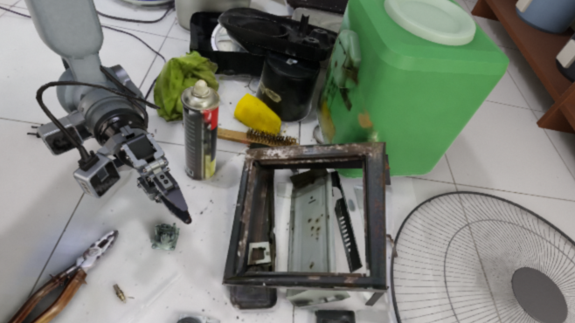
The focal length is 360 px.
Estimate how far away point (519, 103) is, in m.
1.26
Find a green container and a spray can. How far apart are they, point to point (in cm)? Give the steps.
Green container: at (392, 78), depth ≈ 61.5 cm
Spray can: at (201, 99), depth ≈ 61.6 cm
Offset in the image plane ≈ 33.0 cm
Depth offset = 61.6 − 61.5 = 0.1 cm
Straight-line distance = √(offset in the image plane² + depth offset²) = √(33.0² + 0.1²) = 33.0 cm
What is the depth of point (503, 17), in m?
1.47
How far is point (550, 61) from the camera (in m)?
1.28
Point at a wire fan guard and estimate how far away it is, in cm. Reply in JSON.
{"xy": [537, 292], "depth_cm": 67.1}
